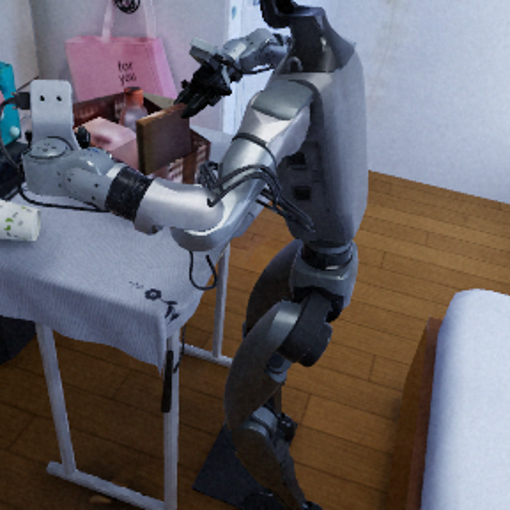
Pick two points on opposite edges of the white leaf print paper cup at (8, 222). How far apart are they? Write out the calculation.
Physical span ≈ 5.9 cm
Edges: (8, 238), (9, 202)
Apparent span = √((9 − 8)² + (238 − 202)²) = 36 px
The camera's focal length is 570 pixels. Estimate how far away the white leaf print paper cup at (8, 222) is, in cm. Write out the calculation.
Depth = focal length × physical span / apparent span = 570 × 5.9 / 36 = 93.4 cm
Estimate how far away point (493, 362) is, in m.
1.191
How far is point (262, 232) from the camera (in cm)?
235.6
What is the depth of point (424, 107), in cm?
265.1
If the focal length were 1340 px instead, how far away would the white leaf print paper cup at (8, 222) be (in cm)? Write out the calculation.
Depth = focal length × physical span / apparent span = 1340 × 5.9 / 36 = 219.6 cm
